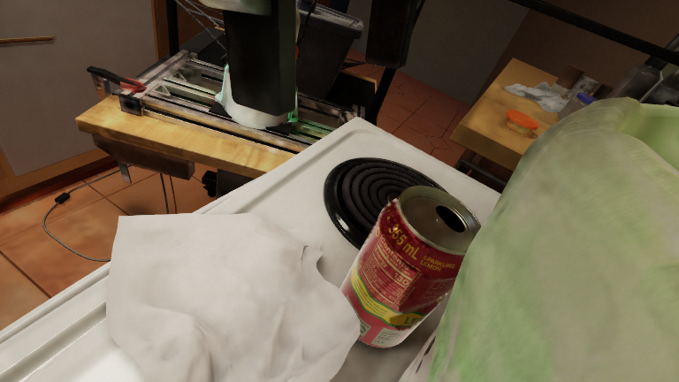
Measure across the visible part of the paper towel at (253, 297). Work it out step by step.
Physical span: about 15.9 cm
Endpoints: (106, 297), (345, 297)
Span in pixels = 345 - 106 = 239 px
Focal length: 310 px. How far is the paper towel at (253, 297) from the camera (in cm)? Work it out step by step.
Distance = focal length * physical span / span in pixels = 310 * 15.9 / 239 = 20.6 cm
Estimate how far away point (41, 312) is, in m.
0.248
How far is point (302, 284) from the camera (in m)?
0.235
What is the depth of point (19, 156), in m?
1.097
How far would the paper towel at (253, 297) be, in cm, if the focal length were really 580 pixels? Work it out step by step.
Distance = focal length * physical span / span in pixels = 580 * 15.9 / 239 = 38.6 cm
